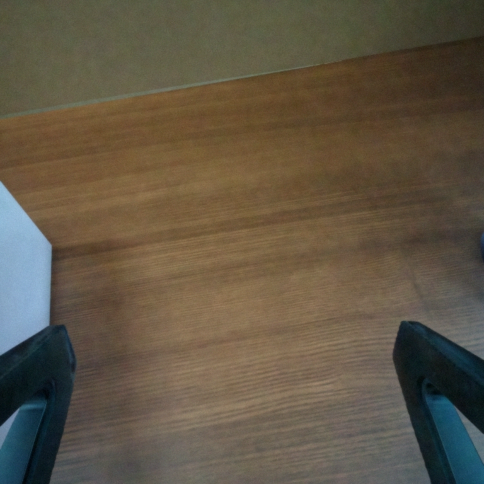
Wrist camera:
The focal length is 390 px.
**Question:** Estimate the camera's range to the surface at <270, 60>.
1: 4809 mm
2: 468 mm
3: 1018 mm
4: 2213 mm
**Answer:** 2

**Question:** Find how much the surface at <270, 60> is above or below the end effector axis, per the wrist camera.
**Answer:** 17 mm up

**Question:** In this picture, how far from the camera is the surface at <469, 188>?
1: 101 mm
2: 187 mm
3: 55 mm
4: 346 mm
**Answer:** 4

**Question:** Should the TCP slide left or right to align with the surface at <469, 188>?
1: right
2: left
**Answer:** 1

**Question:** How far laterally do the gripper fingers have to travel to be aligned with the surface at <270, 60>?
1: 35 mm right
2: 35 mm left
**Answer:** 1

**Question:** fingertips—the surface at <387, 89> distance?
1: 1819 mm
2: 700 mm
3: 1128 mm
4: 434 mm
**Answer:** 4

